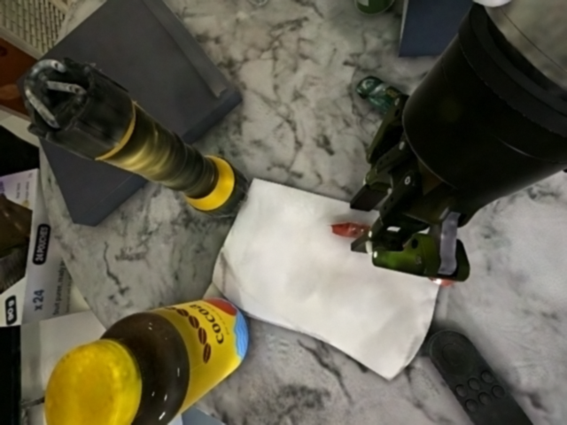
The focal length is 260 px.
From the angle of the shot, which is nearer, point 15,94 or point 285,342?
point 285,342

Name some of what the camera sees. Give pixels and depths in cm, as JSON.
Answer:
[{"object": "yellow jar", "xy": [170, 349], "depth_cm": 17.9}, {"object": "small dark toy car", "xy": [376, 96], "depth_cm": 28.9}]

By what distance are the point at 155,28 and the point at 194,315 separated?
425 mm

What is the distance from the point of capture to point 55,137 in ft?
0.46

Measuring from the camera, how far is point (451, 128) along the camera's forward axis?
0.362 feet

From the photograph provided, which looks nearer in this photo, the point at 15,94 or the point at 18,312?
the point at 18,312

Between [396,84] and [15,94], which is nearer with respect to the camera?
[396,84]

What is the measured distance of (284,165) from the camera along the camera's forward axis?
1.054ft

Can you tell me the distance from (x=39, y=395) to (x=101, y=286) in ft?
1.22

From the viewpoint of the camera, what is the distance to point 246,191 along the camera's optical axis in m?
0.31

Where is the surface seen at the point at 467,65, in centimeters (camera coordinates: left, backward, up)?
(-6.9, -9.9, 5.5)

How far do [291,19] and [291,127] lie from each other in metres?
0.16

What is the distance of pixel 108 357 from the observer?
15.2 cm

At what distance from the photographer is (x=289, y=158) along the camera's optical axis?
0.32 metres

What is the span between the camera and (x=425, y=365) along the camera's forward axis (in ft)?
0.80

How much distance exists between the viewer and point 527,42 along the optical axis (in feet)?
0.25

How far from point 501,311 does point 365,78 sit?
27.1 cm

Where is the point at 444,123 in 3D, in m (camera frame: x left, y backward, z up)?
(-0.068, -0.112, 0.038)
